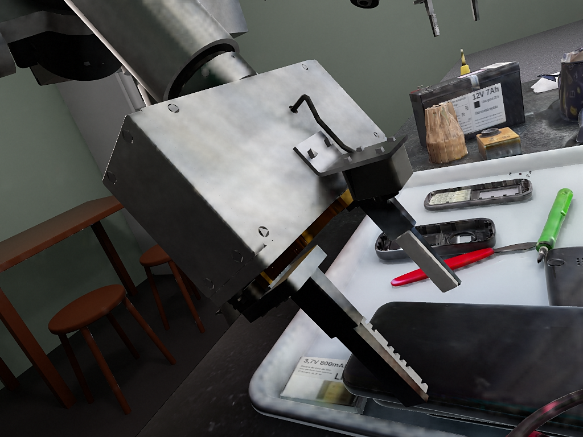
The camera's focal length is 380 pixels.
Operator: How far from the camera would you say the light brown holder at (442,123) is?
[a] 0.989 m
[b] 0.539 m
Robot: b
Operator: Is it the spot at (460,173) or the spot at (211,265) that's farther from the camera?
[a] the spot at (460,173)
[b] the spot at (211,265)
Robot: a
Operator: Need to know how much deeper the spot at (146,3) is than the spot at (224,214).
[a] 0.026 m
[b] 0.042 m
Robot: b
Operator: please estimate depth for the spot at (328,395)
[a] 0.410 m
[b] 0.220 m
Robot: b
